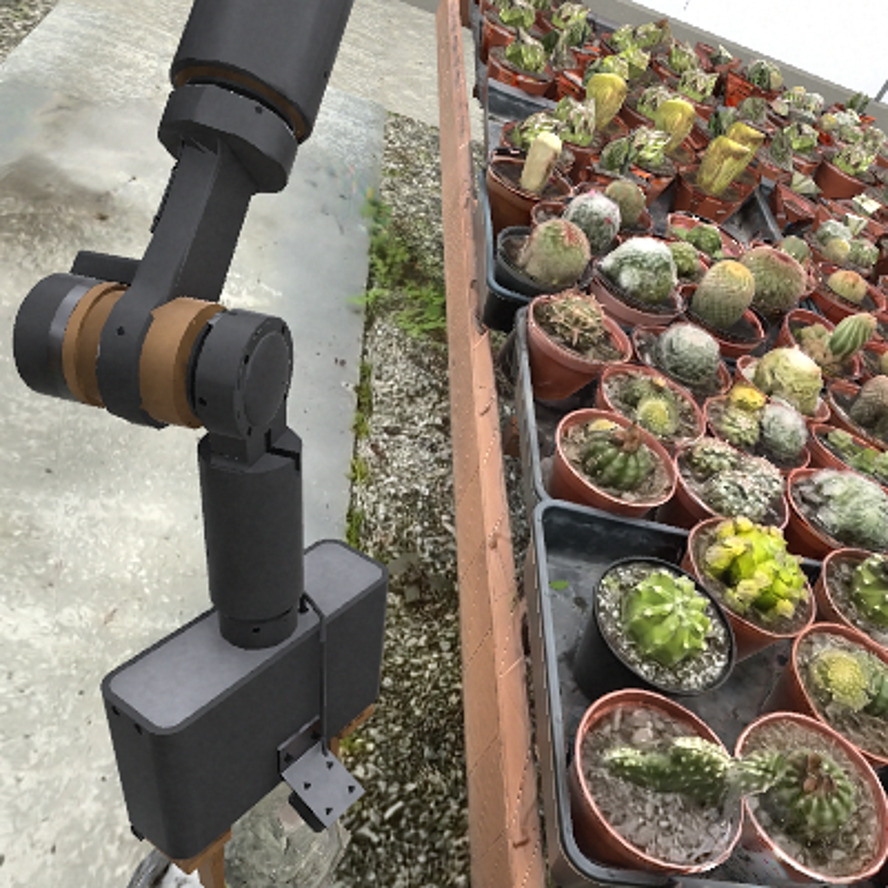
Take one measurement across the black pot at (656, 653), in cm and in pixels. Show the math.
Real span ~ 9.7 cm
Edge pixels: (584, 630), (729, 626)
Span in the image = sqrt((729 - 584)**2 + (630 - 626)**2) = 145 px
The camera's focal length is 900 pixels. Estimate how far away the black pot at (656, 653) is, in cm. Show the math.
Distance = focal length * real span / span in the image = 900 * 9.7 / 145 = 60.2 cm
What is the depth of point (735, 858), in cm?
52.4
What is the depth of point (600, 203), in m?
0.901
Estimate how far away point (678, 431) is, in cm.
74.9
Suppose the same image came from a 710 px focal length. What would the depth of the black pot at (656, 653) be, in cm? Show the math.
Distance = focal length * real span / span in the image = 710 * 9.7 / 145 = 47.5 cm
